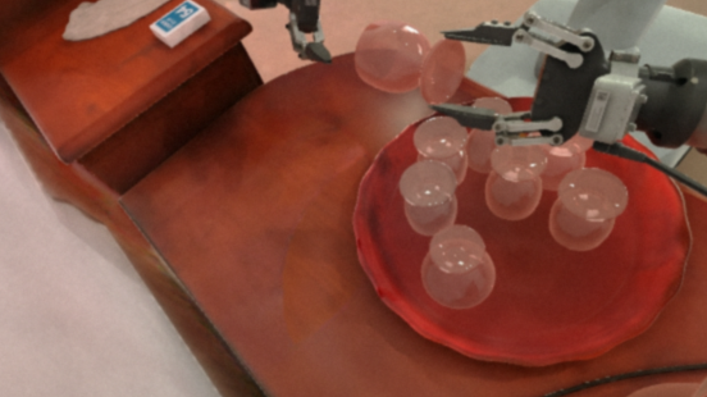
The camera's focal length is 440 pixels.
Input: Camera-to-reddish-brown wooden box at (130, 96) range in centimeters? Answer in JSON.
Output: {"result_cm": 63.4}
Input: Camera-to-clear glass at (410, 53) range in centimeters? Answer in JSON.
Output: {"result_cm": 39.8}
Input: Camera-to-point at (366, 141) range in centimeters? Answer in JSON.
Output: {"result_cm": 68.1}
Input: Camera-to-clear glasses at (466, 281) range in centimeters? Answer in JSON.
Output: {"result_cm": 49.0}
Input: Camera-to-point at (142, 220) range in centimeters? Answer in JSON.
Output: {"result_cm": 69.2}
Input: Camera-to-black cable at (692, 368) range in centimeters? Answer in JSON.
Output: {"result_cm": 43.7}
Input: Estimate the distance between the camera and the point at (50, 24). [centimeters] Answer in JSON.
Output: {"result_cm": 79.7}
